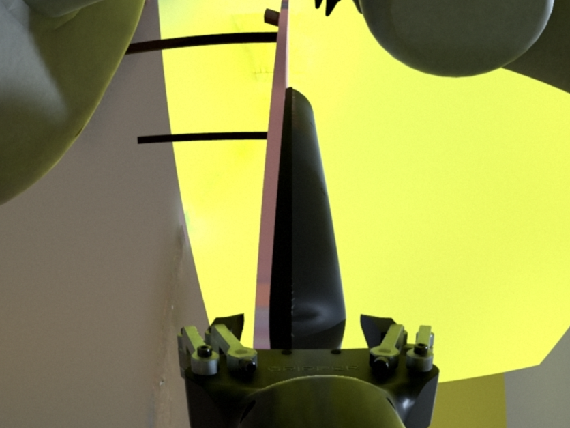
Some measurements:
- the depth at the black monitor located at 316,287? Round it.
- 18 centimeters.
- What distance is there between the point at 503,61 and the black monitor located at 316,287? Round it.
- 21 centimeters.
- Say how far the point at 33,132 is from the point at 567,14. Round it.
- 46 centimeters.
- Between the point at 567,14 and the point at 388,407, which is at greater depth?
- The point at 567,14.
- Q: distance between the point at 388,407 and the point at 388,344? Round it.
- 5 centimeters.
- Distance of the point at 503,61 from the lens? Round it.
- 20 centimeters.
